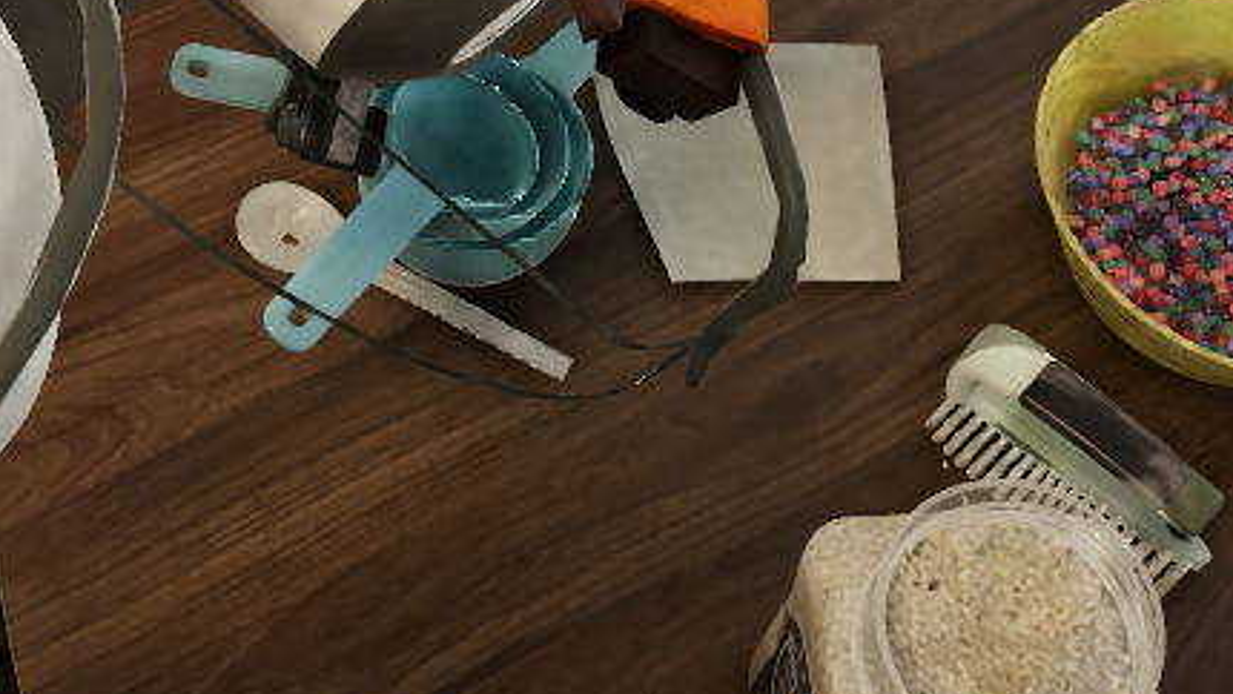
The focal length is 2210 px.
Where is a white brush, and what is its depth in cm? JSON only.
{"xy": [1079, 437], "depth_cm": 77.9}
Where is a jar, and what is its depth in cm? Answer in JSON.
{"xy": [873, 678], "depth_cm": 65.7}
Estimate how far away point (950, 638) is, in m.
0.676
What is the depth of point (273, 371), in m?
0.861
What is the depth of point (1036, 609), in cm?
67.9
